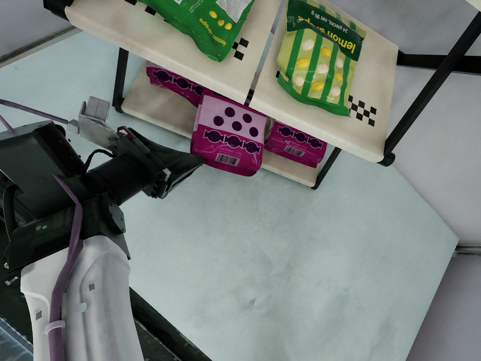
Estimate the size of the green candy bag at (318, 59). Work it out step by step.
Actual size ≈ 14.5 cm
Endpoints: (311, 105), (328, 8)
Size in the image = sqrt((328 - 311)^2 + (105 - 8)^2) = 98 px
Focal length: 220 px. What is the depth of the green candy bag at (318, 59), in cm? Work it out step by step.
Distance from the camera = focal length * actual size / size in the image = 220 * 14.5 / 98 = 32.6 cm
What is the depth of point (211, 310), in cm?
44.8
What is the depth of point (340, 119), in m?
0.34
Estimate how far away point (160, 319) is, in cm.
43.0
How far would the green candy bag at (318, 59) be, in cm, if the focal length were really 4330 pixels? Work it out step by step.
Distance from the camera = focal length * actual size / size in the image = 4330 * 14.5 / 98 = 640.7 cm
